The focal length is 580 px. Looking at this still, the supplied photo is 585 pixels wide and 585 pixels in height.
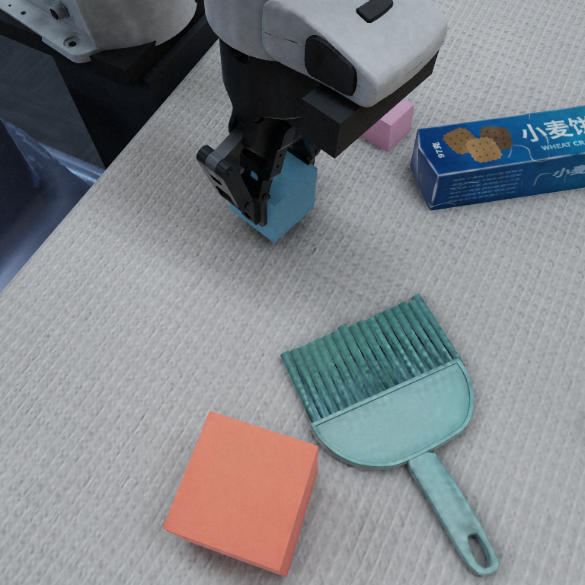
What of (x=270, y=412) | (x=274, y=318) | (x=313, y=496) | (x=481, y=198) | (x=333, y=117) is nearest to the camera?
(x=333, y=117)

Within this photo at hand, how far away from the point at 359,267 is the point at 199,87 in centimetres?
26.0

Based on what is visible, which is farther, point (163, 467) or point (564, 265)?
point (564, 265)

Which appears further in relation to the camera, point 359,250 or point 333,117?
point 359,250

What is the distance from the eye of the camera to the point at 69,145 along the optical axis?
4.975ft

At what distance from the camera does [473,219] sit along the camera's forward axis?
0.493 meters

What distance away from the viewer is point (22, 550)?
379mm

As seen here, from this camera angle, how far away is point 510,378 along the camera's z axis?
425 mm

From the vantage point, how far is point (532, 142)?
0.477 meters

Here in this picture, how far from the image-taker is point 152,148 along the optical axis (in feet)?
1.784

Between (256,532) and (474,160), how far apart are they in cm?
33.1

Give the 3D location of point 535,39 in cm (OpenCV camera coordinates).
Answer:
(25.2, -26.2, 59.9)

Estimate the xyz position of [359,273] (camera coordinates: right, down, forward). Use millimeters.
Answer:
(55, -15, 472)

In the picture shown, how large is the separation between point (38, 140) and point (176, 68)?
3.521ft

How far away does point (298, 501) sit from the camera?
32.2 centimetres

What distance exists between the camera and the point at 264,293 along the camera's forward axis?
1.527 feet

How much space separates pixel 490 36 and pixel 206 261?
1.275ft
